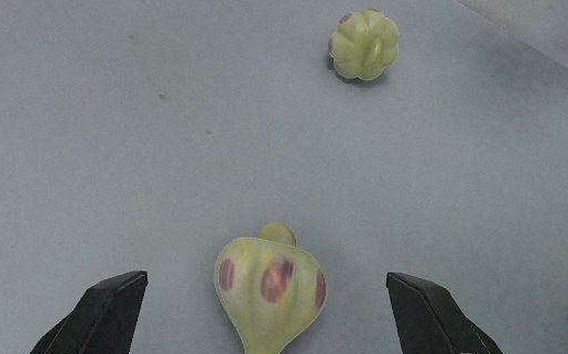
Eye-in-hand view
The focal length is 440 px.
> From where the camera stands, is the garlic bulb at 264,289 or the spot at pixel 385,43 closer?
the garlic bulb at 264,289
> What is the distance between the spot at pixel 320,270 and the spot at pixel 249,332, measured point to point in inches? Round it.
about 2 inches
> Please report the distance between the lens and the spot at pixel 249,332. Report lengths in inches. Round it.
about 8 inches
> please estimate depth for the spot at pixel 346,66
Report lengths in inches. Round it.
about 15 inches
